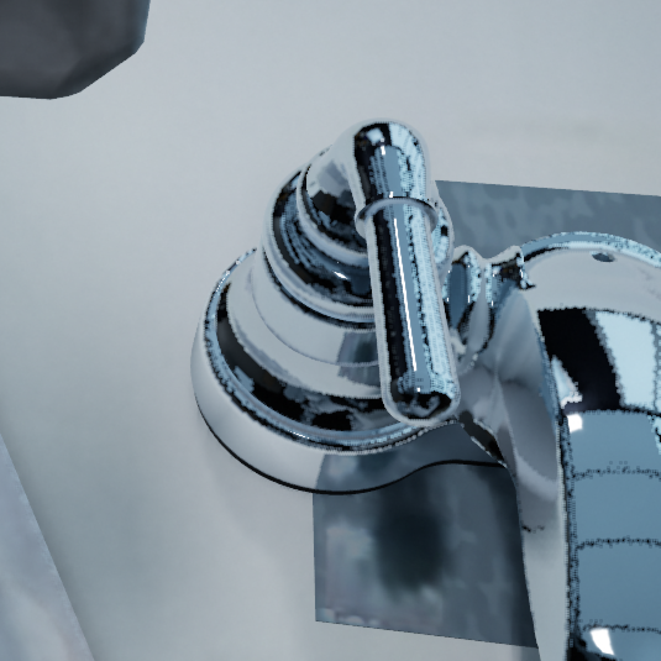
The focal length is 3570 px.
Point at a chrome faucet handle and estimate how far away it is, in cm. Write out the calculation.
Position in the image: (355, 219)
Opposite edges: (250, 278), (449, 270)
Size in the image = sqrt((449 - 250)^2 + (278 - 270)^2) = 199 px
Physical size ≈ 3.9 cm
Distance from the camera = focal length * physical size / size in the image = 3570 * 3.9 / 199 = 70.0 cm
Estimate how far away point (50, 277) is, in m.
0.733
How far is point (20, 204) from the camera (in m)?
0.743
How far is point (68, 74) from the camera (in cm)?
42.0
